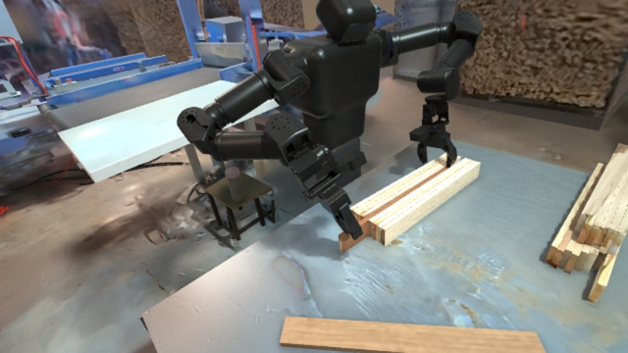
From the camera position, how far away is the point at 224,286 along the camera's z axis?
799 millimetres

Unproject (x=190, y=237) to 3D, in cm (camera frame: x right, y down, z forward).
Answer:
(-83.3, 41.5, 200.8)

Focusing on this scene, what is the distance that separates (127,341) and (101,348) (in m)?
0.112

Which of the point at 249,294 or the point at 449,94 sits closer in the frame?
the point at 249,294

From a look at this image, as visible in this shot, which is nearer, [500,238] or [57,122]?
[500,238]

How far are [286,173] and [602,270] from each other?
2.179 meters

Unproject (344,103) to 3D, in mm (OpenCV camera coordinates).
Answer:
(106, -250, 1015)

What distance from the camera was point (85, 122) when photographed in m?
1.515

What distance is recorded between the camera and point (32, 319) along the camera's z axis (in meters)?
1.569

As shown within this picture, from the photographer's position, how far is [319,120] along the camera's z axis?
1039 mm

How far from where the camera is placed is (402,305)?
2.280ft

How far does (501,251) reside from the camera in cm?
80.0

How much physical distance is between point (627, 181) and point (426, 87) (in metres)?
0.596

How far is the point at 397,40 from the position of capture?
1098 mm

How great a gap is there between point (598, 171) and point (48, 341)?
2414 mm

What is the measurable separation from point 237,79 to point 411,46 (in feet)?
4.162

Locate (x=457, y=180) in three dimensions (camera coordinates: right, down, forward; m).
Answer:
(0.490, 0.015, 1.013)

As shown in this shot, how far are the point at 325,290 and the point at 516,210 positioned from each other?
26.00 inches

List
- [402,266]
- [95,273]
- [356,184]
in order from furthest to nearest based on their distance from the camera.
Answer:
[95,273] > [356,184] > [402,266]

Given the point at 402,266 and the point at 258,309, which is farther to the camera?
the point at 402,266

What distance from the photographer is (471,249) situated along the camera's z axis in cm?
81.7

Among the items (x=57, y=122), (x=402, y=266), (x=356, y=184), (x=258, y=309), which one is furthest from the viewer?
(x=57, y=122)

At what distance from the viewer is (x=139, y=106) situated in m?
1.643
